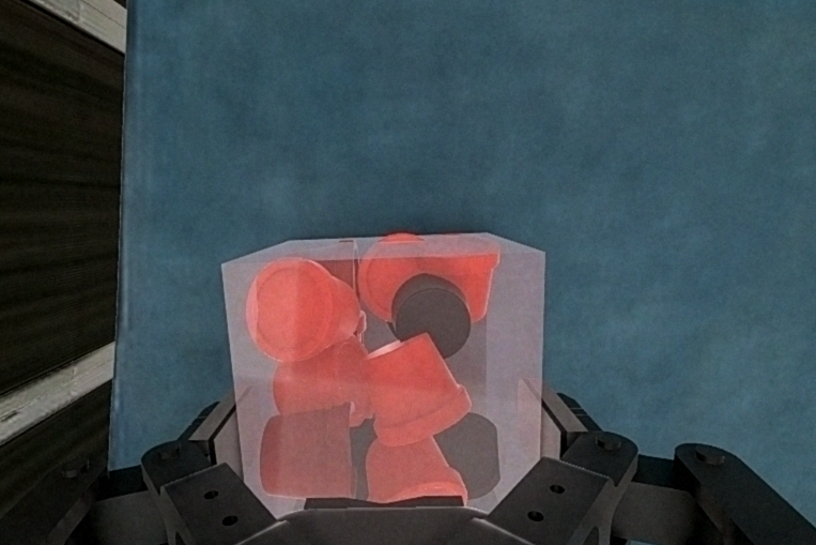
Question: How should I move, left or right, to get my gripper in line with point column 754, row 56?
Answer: right

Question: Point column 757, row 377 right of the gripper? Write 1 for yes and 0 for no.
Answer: 1

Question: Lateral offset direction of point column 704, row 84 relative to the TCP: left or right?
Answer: right

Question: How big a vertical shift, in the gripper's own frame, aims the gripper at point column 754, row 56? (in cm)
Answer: up by 12.2

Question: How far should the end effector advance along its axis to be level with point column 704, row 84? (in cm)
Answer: 4.8

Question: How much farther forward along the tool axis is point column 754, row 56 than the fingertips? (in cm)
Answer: 4.8

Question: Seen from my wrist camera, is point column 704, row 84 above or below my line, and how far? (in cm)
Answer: up by 11.2

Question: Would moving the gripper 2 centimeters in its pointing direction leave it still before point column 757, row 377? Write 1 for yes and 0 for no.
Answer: 1

